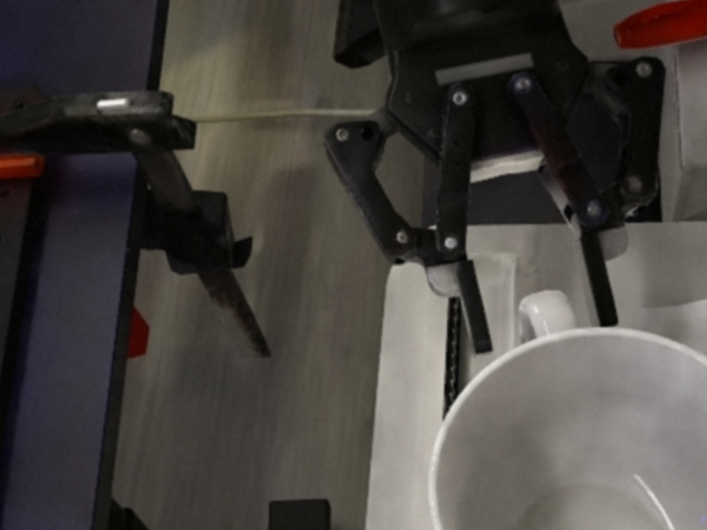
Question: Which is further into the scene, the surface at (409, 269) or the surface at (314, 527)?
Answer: For the surface at (409, 269) versus the surface at (314, 527), the deeper object is the surface at (314, 527).

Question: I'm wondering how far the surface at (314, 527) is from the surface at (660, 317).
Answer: The 3D distance between the surface at (660, 317) and the surface at (314, 527) comes to 99.1 centimetres.

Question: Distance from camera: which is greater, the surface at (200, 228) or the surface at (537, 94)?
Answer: Between the surface at (200, 228) and the surface at (537, 94), the object deeper in the scene is the surface at (200, 228).

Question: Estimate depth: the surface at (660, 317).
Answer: As far as I can tell, the surface at (660, 317) is 53.7 centimetres from the camera.

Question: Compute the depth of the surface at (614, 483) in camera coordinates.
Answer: The distance from the camera to the surface at (614, 483) is 49.1 centimetres.

